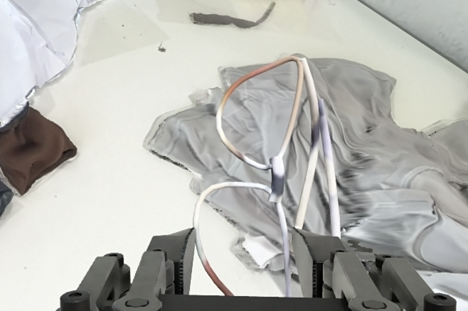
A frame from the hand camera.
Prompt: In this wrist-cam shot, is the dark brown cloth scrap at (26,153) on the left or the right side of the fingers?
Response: Left

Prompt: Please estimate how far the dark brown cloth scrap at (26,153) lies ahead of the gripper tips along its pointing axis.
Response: 284 mm

